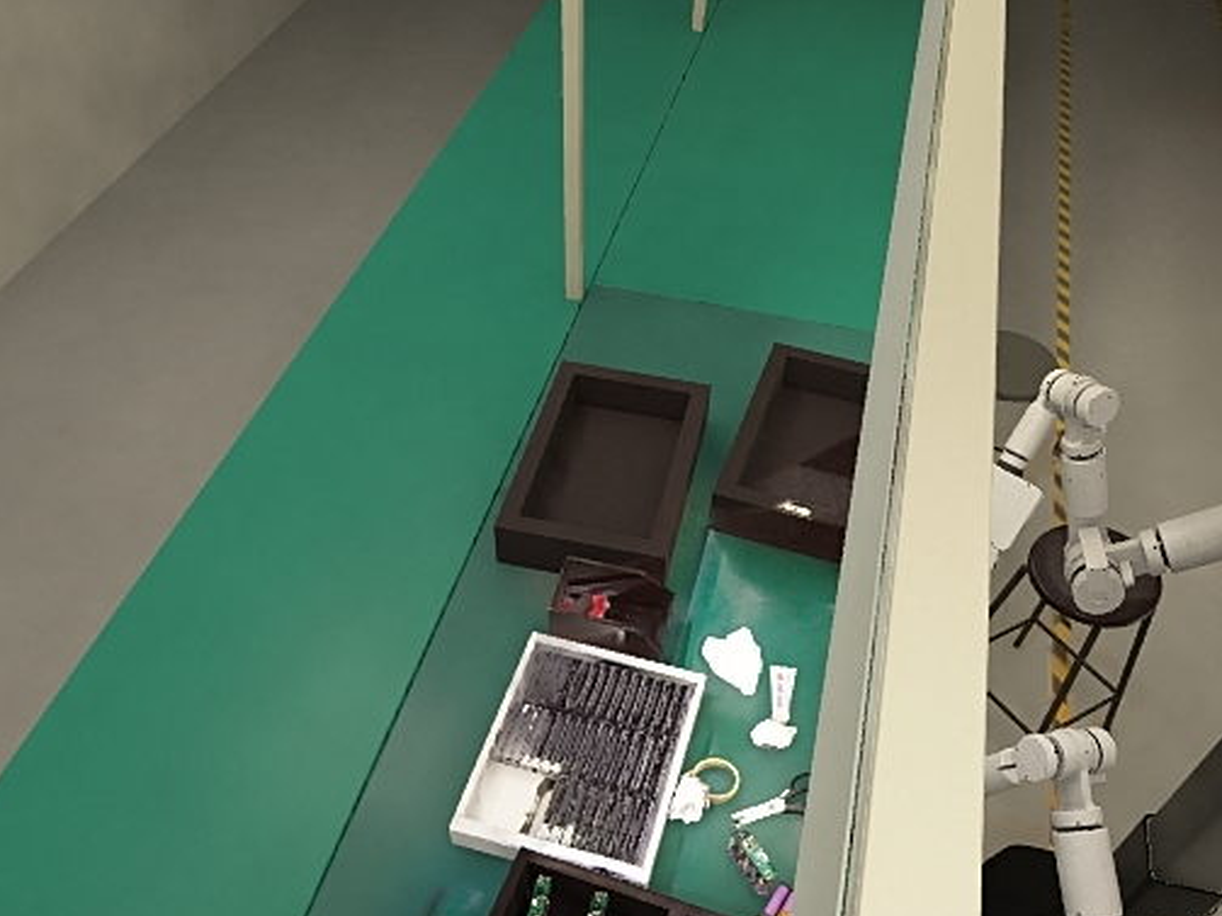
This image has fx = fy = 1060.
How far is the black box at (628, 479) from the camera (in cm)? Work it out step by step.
True span ≈ 37.6 cm
Edge pixels: (524, 453), (687, 494)
Apparent span = sqrt((687 - 524)^2 + (494 - 453)^2) = 168 px
Depth = focal length * true span / apparent span = 1060 * 37.6 / 168 = 237.2 cm
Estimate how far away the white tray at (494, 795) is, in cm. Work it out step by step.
True span ≈ 35.9 cm
Edge pixels: (489, 733), (674, 786)
Apparent span = sqrt((674 - 489)^2 + (786 - 733)^2) = 192 px
Depth = focal length * true span / apparent span = 1060 * 35.9 / 192 = 198.2 cm
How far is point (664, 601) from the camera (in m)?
2.22
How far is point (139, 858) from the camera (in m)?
1.85
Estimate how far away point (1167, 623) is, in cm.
329.2
